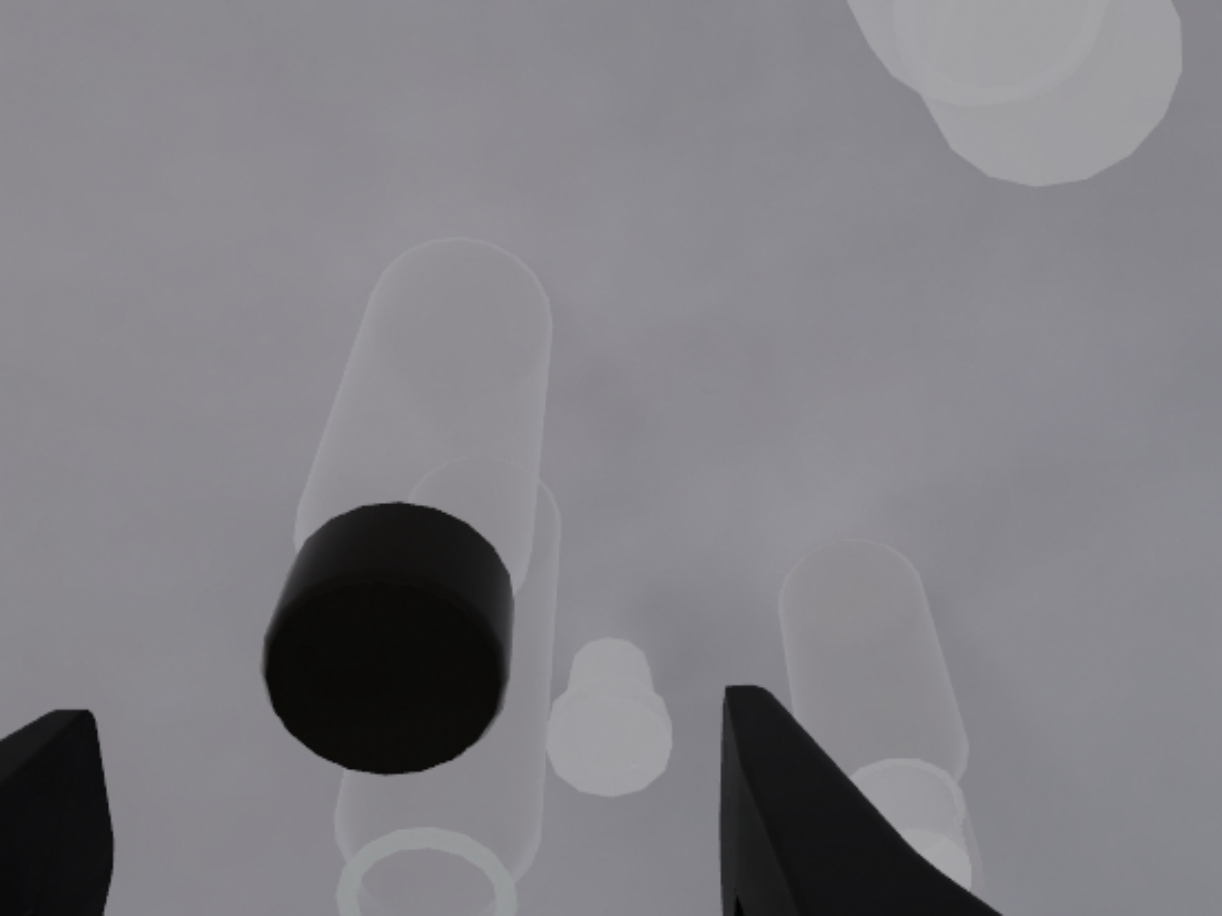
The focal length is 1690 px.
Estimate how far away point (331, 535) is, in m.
0.135
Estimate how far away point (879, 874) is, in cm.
8.3
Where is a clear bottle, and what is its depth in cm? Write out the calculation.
Pixel: (866, 659)
Opposite edges: (791, 691), (939, 649)
Size in the image = sqrt((939 - 791)^2 + (691 - 649)^2) = 154 px
True size ≈ 1.7 cm
Distance = focal length * true size / size in the image = 1690 * 1.7 / 154 = 18.7 cm
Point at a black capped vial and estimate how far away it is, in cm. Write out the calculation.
Pixel: (440, 387)
Opposite edges: (306, 486), (534, 525)
Size in the image = sqrt((534 - 306)^2 + (525 - 486)^2) = 231 px
True size ≈ 2.0 cm
Distance = focal length * true size / size in the image = 1690 * 2.0 / 231 = 14.6 cm
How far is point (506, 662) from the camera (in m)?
0.132
